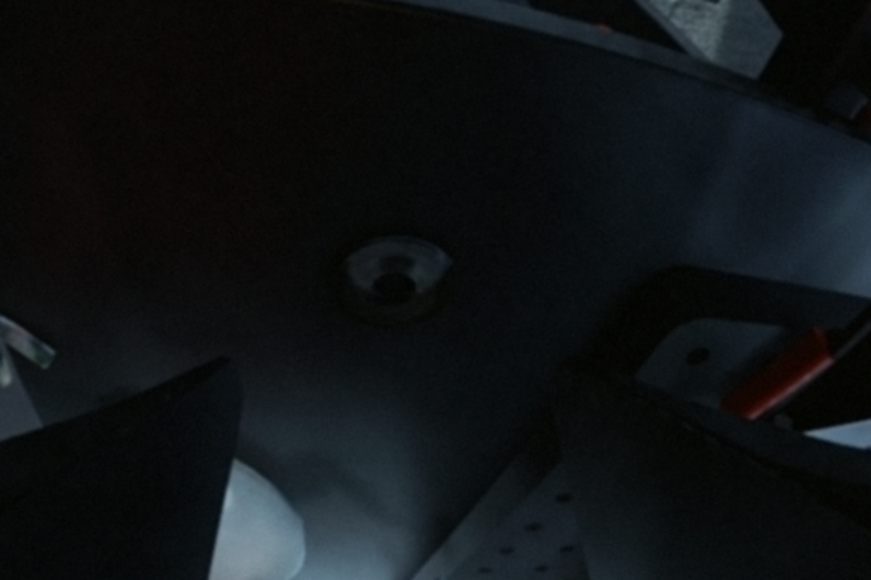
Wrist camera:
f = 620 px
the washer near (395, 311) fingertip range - 0.018 metres
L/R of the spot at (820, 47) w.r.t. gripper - right
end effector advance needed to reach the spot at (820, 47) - 0.059 metres
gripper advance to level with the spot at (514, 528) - 0.012 metres
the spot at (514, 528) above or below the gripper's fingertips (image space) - below
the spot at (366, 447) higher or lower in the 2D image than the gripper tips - lower
